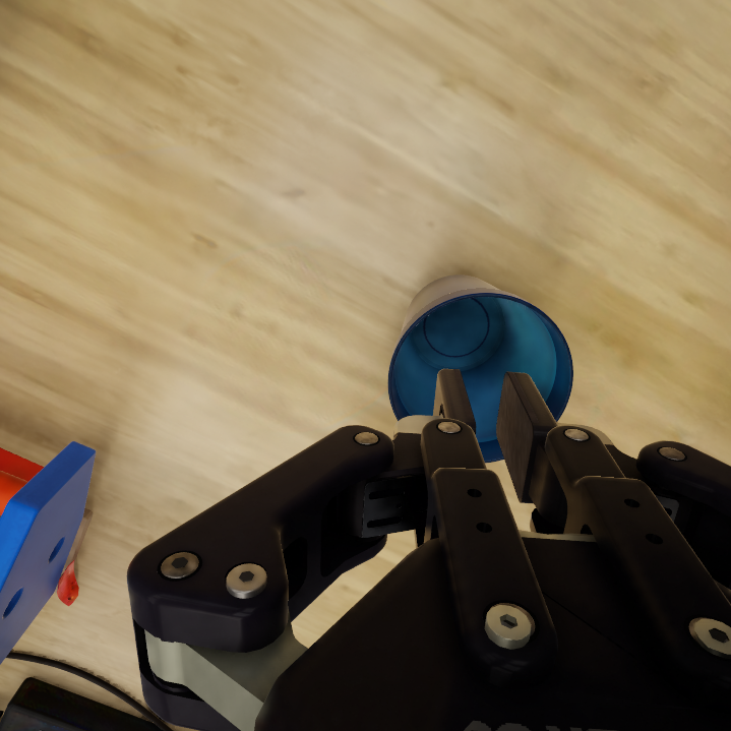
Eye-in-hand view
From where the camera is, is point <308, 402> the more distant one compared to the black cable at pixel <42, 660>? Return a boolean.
false
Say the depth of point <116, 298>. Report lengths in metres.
0.313 metres
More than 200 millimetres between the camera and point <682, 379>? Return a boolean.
true
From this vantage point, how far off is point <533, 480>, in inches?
5.4 inches
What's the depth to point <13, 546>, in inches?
10.0 inches
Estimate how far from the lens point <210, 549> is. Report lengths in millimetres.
86 millimetres
